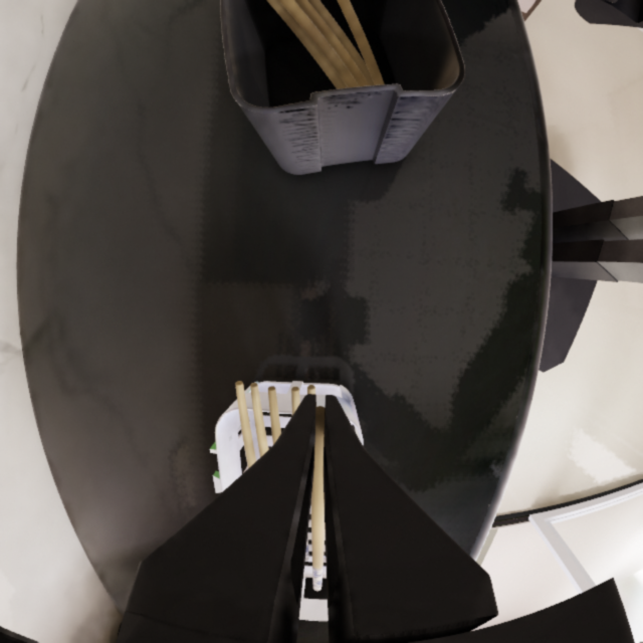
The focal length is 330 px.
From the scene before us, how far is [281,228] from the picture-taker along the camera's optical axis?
0.799ft

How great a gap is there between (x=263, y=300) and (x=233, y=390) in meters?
0.081

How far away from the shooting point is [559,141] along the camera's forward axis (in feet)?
3.088

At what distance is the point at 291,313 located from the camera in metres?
0.254

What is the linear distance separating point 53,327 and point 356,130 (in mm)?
341

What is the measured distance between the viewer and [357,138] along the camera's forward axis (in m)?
0.175

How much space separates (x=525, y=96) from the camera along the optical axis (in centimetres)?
21.2

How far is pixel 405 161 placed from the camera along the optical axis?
0.230m

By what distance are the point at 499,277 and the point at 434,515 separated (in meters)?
0.239

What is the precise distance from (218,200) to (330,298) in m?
0.120

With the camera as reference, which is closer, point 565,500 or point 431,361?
point 431,361

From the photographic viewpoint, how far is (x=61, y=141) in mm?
235

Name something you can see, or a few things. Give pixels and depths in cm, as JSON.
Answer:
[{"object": "wooden chopstick", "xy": [328, 54], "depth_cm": 15.7}]

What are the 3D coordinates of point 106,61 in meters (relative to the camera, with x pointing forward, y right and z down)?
(0.219, -0.230, -0.279)

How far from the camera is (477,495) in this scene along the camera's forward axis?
275 millimetres

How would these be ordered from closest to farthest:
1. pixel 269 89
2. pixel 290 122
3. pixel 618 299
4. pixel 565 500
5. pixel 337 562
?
pixel 337 562 → pixel 290 122 → pixel 269 89 → pixel 618 299 → pixel 565 500

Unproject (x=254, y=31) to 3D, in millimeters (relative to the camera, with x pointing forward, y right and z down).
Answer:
(175, -50, -218)

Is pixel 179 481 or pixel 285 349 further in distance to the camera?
pixel 179 481
